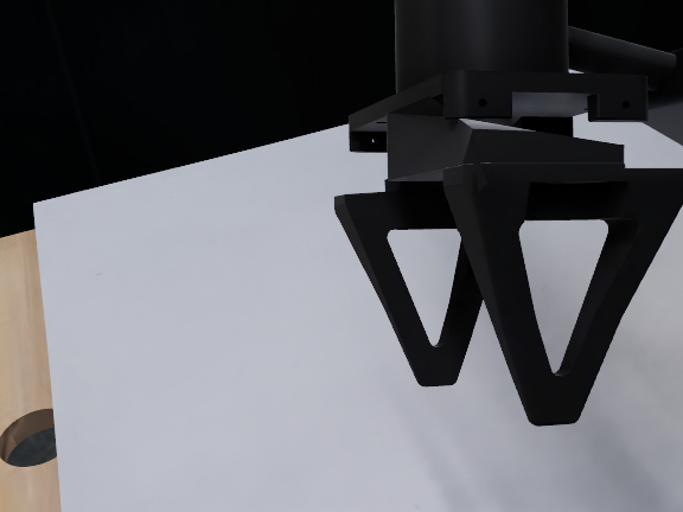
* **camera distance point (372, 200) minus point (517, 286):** 99mm
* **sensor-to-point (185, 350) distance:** 639mm
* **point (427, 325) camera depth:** 630mm
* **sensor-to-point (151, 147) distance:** 1744mm
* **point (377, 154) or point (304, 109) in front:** point (377, 154)
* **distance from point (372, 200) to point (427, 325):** 260mm
